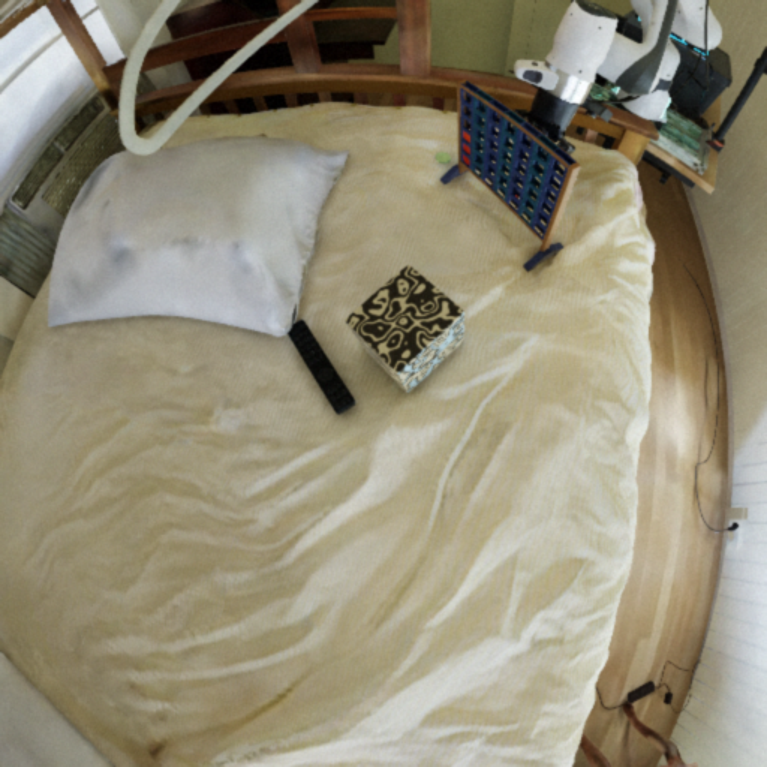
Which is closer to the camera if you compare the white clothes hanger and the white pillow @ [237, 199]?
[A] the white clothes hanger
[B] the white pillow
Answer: A
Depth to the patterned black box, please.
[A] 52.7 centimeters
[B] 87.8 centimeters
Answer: A
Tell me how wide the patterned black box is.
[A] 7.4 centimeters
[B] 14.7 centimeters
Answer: B
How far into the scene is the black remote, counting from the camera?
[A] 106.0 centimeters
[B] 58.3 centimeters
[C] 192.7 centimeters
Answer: B
